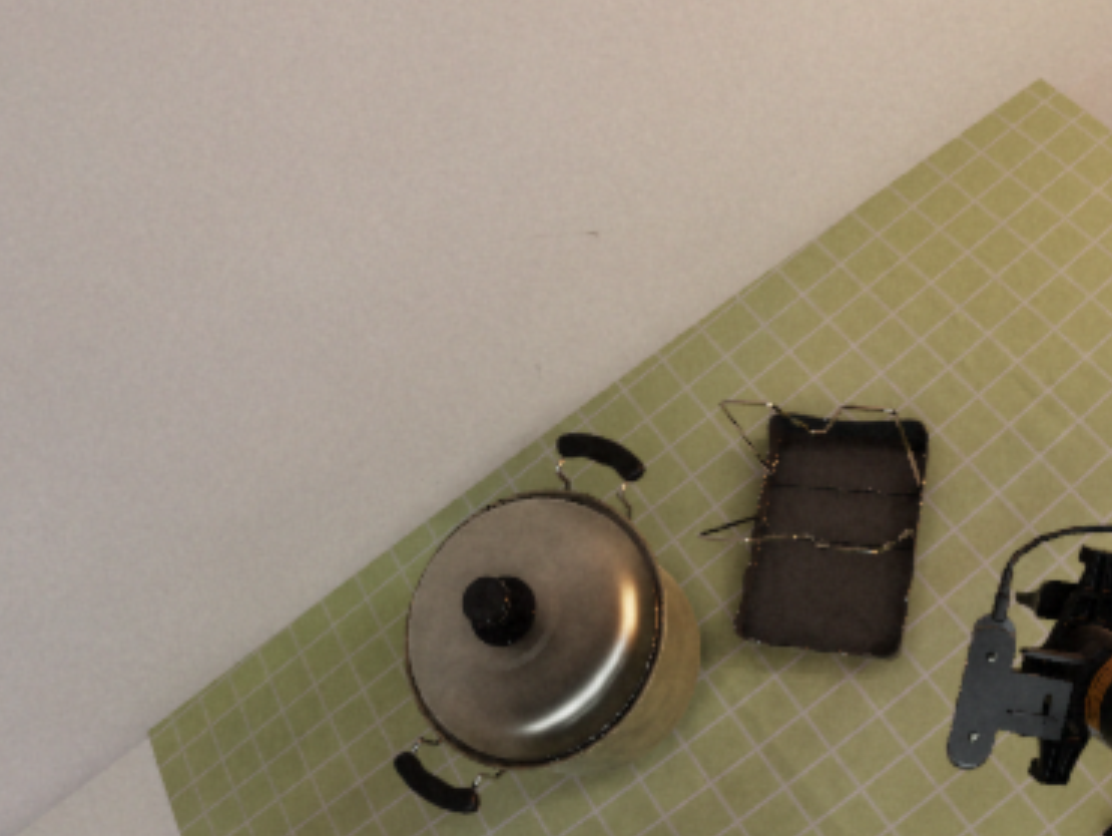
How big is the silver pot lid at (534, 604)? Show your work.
Physical size ≈ 20.1 cm
Edges: (534, 499), (534, 763)
Size in pixels = 763 − 499 = 264 px
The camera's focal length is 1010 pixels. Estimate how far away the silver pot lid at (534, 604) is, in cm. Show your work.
Distance from the camera = focal length × physical size ÷ size in pixels = 1010 × 20.1 ÷ 264 = 76.9 cm
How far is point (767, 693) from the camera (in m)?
0.804
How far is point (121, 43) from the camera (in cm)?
51.2
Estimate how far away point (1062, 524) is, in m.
0.775
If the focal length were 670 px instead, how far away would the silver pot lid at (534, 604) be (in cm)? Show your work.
Distance from the camera = focal length × physical size ÷ size in pixels = 670 × 20.1 ÷ 264 = 51.0 cm
